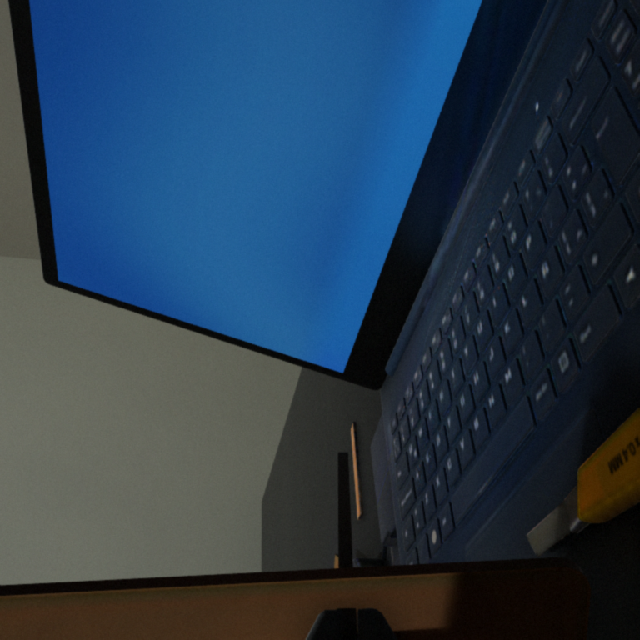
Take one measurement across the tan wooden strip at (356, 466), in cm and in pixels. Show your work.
Actual span ≈ 9.1 cm
Endpoints: (353, 423), (360, 519)
Span in pixels = √((360 − 353)² + (519 − 423)²) = 96 px
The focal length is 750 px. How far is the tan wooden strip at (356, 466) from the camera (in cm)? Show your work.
Depth = focal length × actual span ÷ span in pixels = 750 × 9.1 ÷ 96 = 71.1 cm
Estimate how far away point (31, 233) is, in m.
1.636
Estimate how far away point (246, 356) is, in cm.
163.2
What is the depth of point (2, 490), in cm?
132.9
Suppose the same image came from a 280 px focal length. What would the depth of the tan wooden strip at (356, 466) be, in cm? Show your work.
Depth = focal length × actual span ÷ span in pixels = 280 × 9.1 ÷ 96 = 26.5 cm
